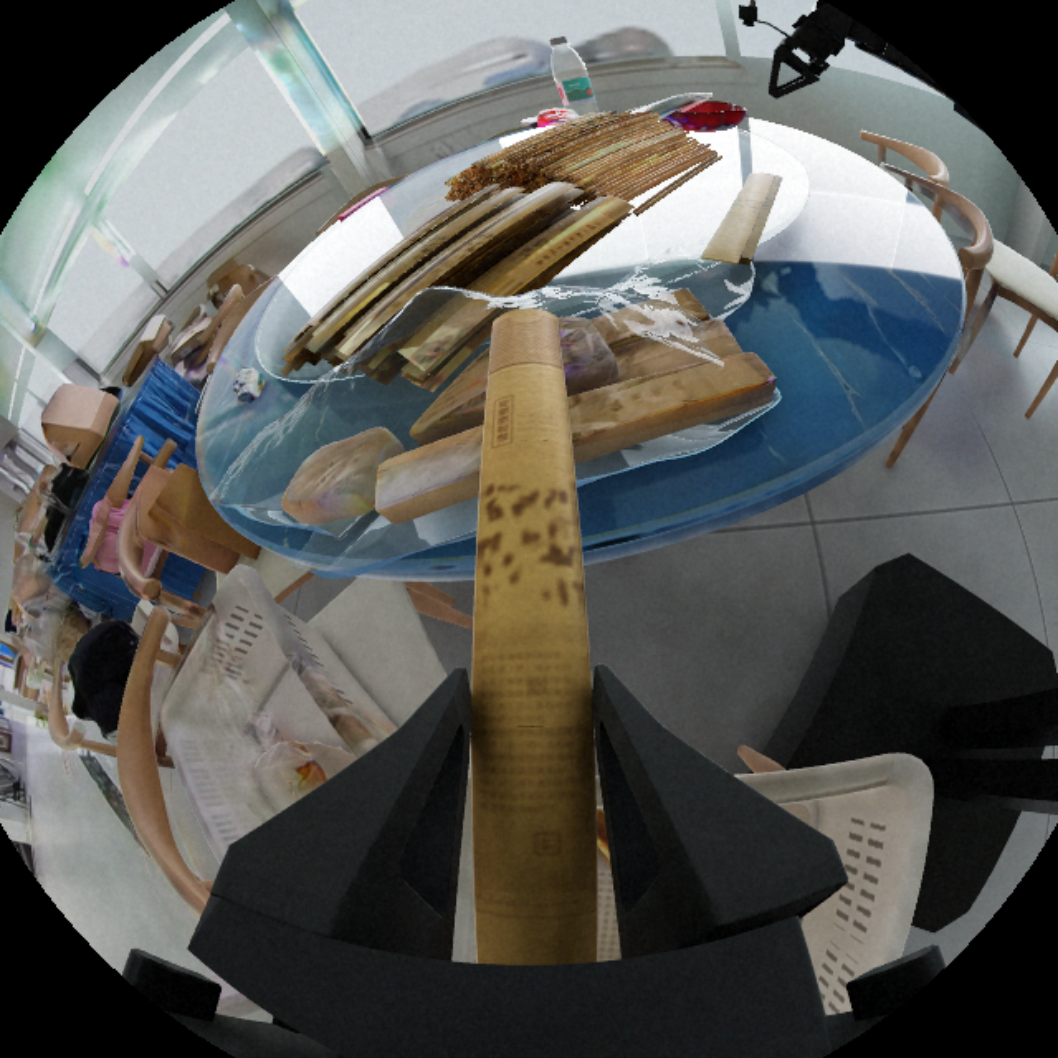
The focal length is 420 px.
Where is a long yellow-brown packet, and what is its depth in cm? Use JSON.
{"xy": [526, 901], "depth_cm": 7.5}
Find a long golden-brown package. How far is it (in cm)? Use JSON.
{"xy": [706, 394], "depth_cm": 21.7}
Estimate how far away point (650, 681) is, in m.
0.864
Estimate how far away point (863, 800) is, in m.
0.250
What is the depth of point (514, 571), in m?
0.120
